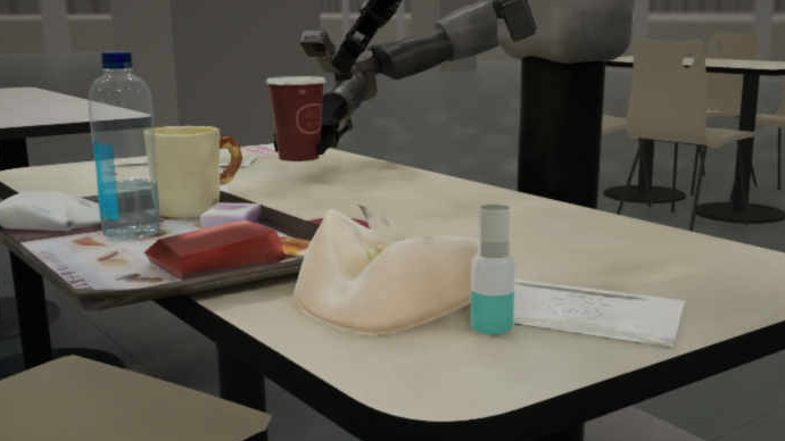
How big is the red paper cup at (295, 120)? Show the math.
True size ≈ 11.6 cm
Opposite edges: (295, 85), (297, 161)
Apparent size = √((297 - 295)² + (161 - 85)²) = 76 px
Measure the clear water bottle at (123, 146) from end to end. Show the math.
True size ≈ 18.6 cm
Opposite edges: (118, 69), (129, 239)
Apparent size = √((129 - 118)² + (239 - 69)²) = 170 px
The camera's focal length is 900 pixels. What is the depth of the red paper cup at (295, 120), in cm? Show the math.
Distance = focal length × true size / apparent size = 900 × 11.6 / 76 = 137.4 cm
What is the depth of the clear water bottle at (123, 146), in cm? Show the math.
Distance = focal length × true size / apparent size = 900 × 18.6 / 170 = 98.5 cm
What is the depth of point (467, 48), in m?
1.62
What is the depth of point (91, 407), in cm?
130.2
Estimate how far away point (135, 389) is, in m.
1.36
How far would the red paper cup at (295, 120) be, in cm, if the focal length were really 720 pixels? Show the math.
Distance = focal length × true size / apparent size = 720 × 11.6 / 76 = 109.9 cm
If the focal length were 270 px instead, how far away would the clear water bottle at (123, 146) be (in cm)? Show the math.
Distance = focal length × true size / apparent size = 270 × 18.6 / 170 = 29.5 cm
